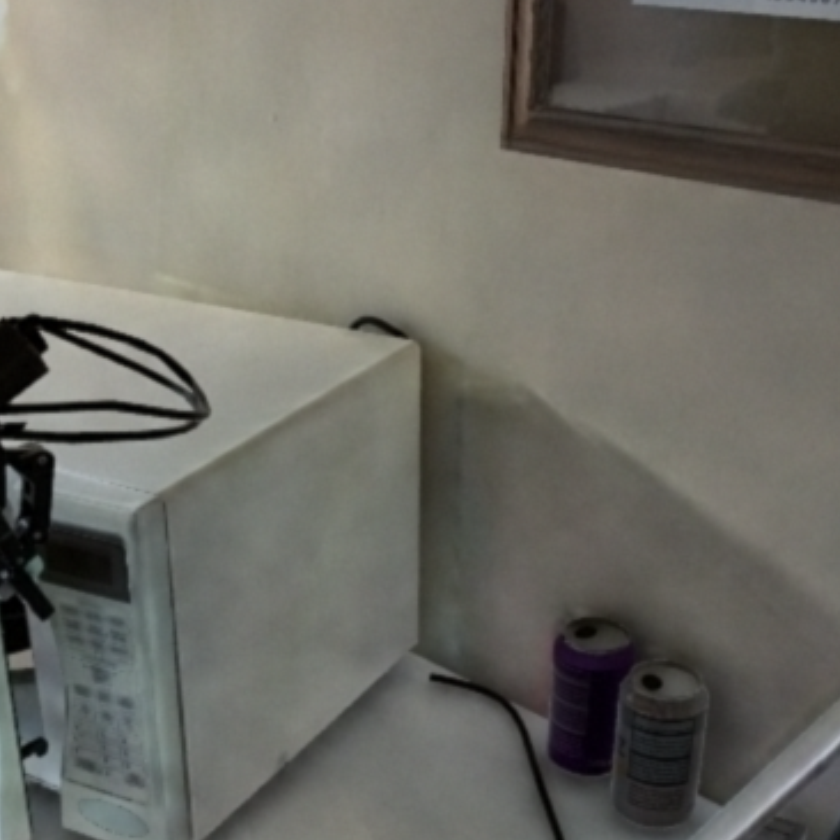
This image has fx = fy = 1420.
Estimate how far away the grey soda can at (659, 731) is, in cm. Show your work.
Real size ≈ 13.0 cm
Edge pixels: (647, 828), (668, 661)
Apparent size = √((668 - 647)² + (828 - 661)²) = 168 px
Depth = focal length · real size / apparent size = 1420 · 13.0 / 168 = 109.9 cm
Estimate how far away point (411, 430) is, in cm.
122.5
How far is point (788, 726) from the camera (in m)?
1.072
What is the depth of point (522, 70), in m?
1.031
